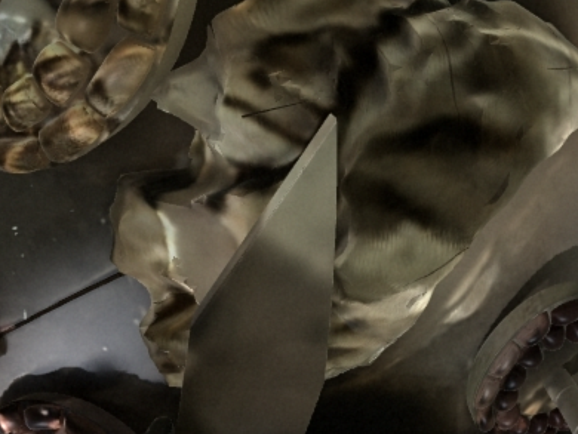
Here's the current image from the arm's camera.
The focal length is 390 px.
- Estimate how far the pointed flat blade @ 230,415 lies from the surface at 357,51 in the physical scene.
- 108 millimeters
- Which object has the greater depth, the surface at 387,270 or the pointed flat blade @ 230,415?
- the surface at 387,270
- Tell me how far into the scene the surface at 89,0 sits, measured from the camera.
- 89 millimeters
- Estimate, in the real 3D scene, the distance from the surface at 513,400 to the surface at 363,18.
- 212 millimeters
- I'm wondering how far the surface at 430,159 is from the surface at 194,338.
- 87 millimeters
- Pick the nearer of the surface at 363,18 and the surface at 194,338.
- the surface at 194,338
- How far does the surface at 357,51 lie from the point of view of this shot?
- 117 millimeters
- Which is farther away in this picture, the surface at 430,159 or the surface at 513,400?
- the surface at 513,400
